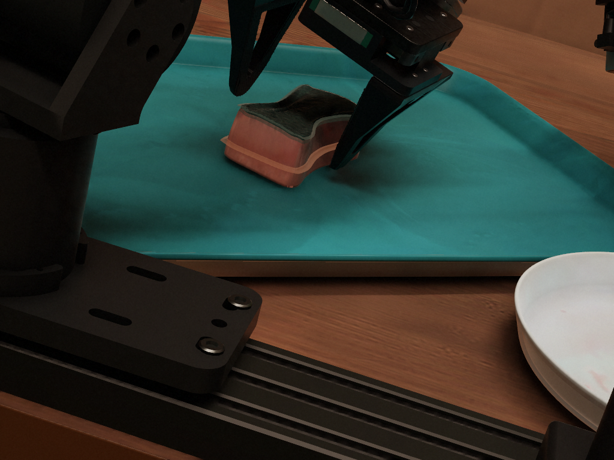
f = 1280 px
The sponge located at (283,152) is at a depth of 68 centimeters.
From where the picture was taken, pixel (194,94) is about 79 centimeters away.
The camera is separated from pixel (241,312) by 48 centimeters.
The estimated distance from the sponge located at (283,152) to pixel (557,228) is 17 centimeters.
